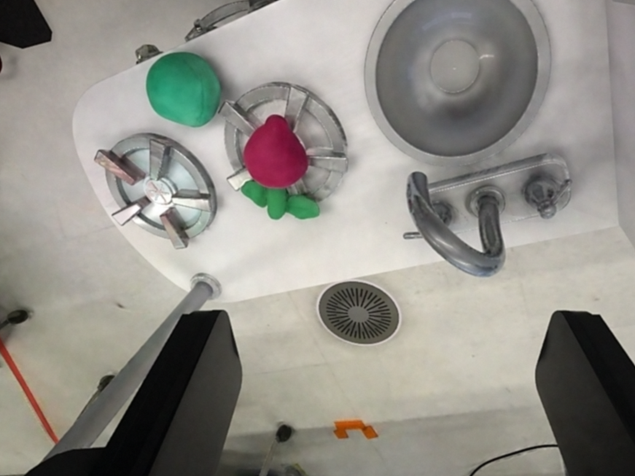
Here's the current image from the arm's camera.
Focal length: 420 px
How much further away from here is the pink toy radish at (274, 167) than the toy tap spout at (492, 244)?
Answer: 3.1 inches.
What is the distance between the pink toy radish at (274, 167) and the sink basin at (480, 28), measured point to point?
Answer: 9.4 inches.
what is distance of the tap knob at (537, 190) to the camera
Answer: 14.3 inches.
